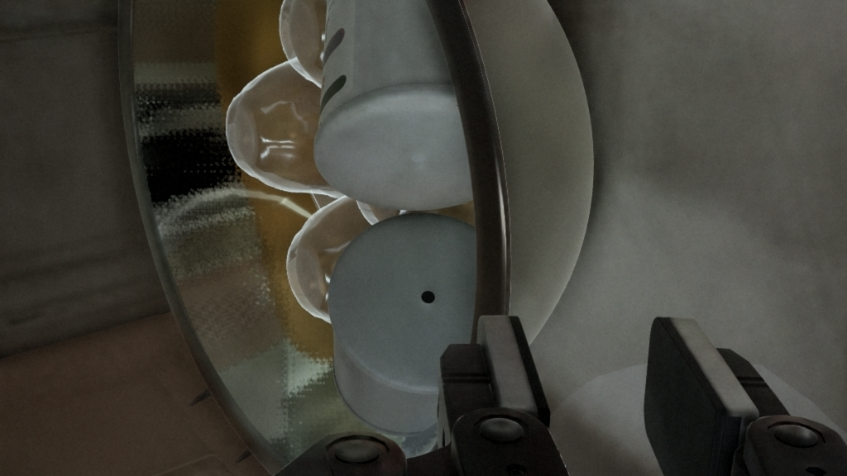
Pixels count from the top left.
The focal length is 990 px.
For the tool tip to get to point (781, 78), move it 6 centimetres to the right, 4 centimetres up and 6 centimetres forward.
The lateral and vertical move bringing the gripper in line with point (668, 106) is 4 centimetres to the right and 3 centimetres up.
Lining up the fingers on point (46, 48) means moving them 14 centimetres to the left and 3 centimetres up.
